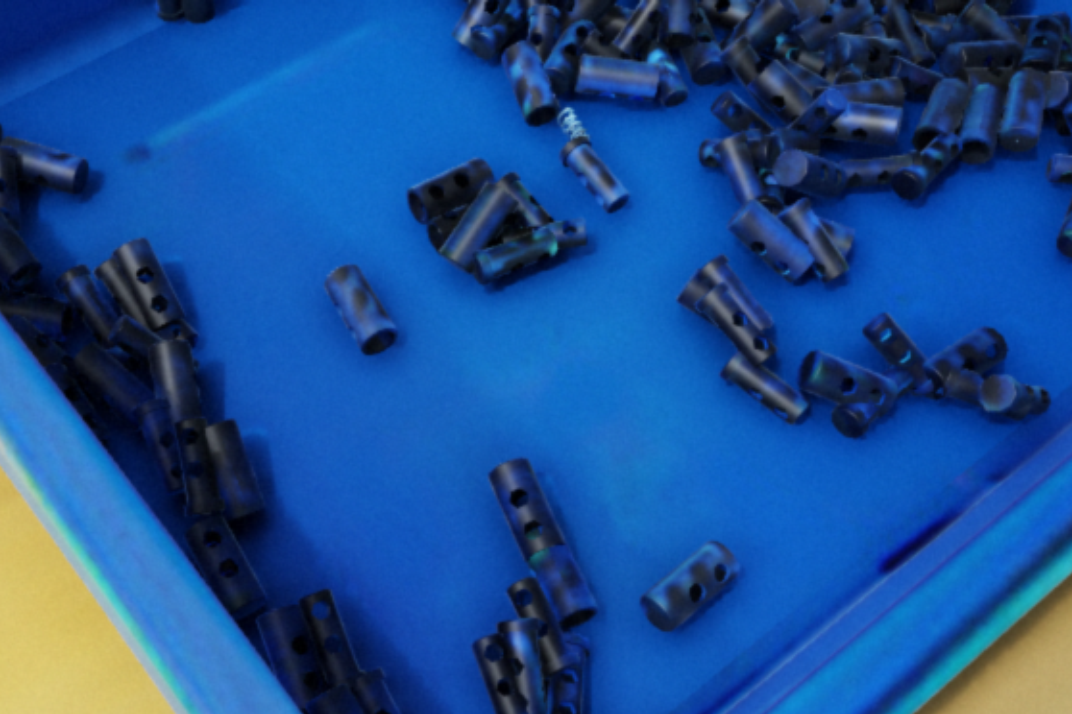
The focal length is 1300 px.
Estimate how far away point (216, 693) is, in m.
0.171
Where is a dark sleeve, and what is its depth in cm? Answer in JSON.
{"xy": [702, 588], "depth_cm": 23.8}
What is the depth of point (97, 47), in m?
0.308
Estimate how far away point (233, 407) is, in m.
0.261
